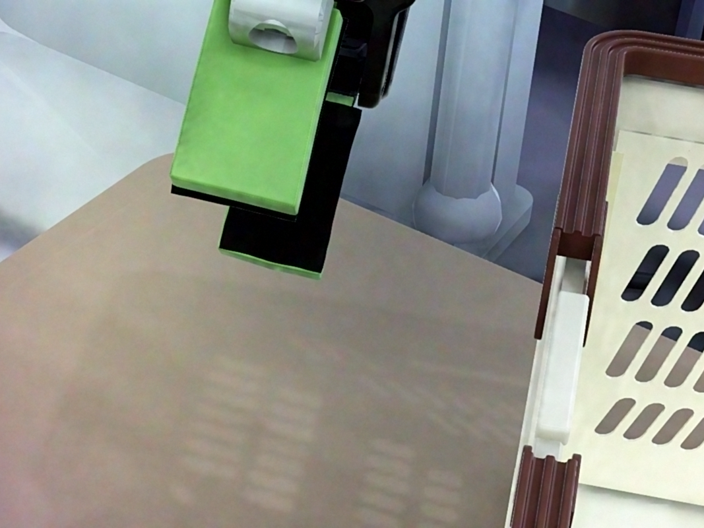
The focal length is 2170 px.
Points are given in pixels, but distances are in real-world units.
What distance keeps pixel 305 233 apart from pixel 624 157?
0.358 metres

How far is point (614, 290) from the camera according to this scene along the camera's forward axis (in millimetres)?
839

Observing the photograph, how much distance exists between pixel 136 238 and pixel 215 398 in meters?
0.125

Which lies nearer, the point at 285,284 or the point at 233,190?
the point at 233,190

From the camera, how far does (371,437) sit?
923mm

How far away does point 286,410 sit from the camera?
932 millimetres

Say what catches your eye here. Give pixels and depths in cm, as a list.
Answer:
- cream basket [701,92]: 78.8 cm

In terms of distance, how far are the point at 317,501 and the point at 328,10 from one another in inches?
20.78

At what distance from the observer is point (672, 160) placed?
805mm

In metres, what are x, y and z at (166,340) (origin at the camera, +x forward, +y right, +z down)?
(0.964, -0.082, 0.034)

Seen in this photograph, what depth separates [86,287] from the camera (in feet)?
3.254

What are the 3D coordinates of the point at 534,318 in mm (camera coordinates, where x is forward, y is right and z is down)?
(1006, 84, 25)

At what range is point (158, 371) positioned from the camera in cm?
94.6

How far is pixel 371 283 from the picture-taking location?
101.6 cm

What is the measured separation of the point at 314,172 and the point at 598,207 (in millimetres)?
236

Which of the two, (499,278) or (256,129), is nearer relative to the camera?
(256,129)

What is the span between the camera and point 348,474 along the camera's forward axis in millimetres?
901

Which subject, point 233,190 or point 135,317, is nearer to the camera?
point 233,190
